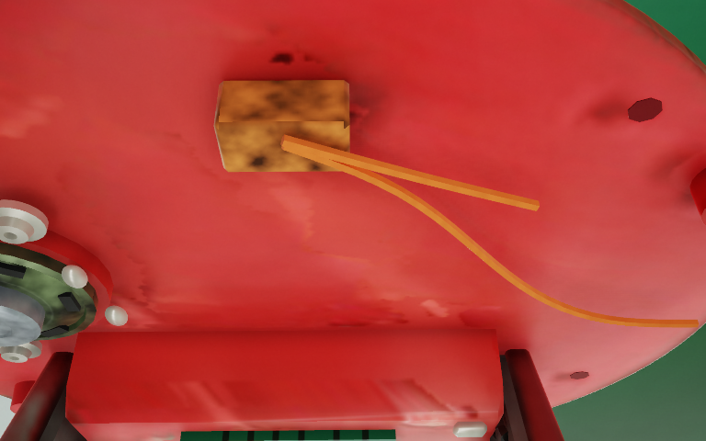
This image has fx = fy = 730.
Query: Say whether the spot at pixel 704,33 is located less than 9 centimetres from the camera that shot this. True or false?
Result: False.
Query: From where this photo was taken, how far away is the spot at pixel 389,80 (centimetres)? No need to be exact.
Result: It's 7 centimetres away.
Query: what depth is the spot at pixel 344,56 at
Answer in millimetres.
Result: Roughly 65 millimetres.
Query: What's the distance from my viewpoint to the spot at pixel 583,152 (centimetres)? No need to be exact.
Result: 8 centimetres.
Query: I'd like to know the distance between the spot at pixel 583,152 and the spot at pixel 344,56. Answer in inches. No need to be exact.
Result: Best guess: 1 inch.
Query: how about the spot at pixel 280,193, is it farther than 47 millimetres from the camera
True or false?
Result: True.
